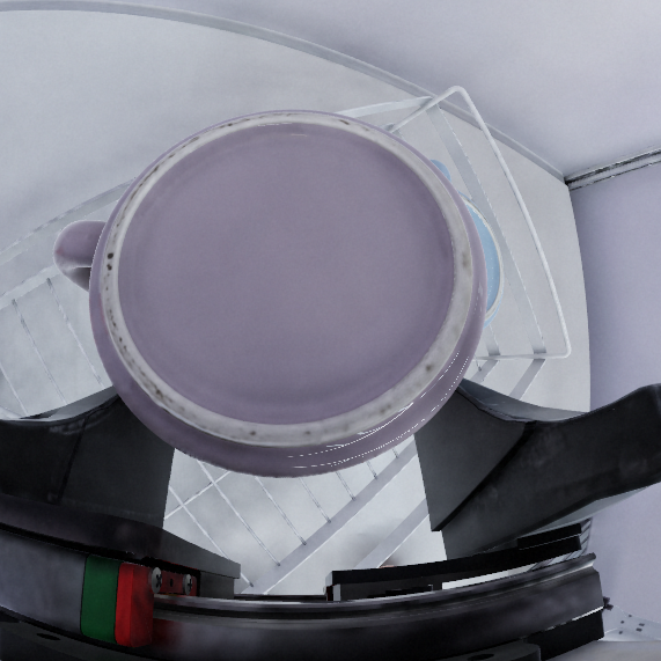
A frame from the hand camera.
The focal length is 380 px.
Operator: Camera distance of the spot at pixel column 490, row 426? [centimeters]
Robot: About 7.9 cm from the camera.
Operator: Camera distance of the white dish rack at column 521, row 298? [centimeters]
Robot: About 32.3 cm from the camera.
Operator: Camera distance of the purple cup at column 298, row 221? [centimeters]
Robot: About 9.3 cm from the camera.
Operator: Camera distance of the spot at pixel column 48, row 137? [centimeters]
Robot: About 22.4 cm from the camera.
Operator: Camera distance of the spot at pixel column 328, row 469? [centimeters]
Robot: About 7.5 cm from the camera.
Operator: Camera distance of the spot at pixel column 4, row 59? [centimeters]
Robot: About 19.4 cm from the camera.
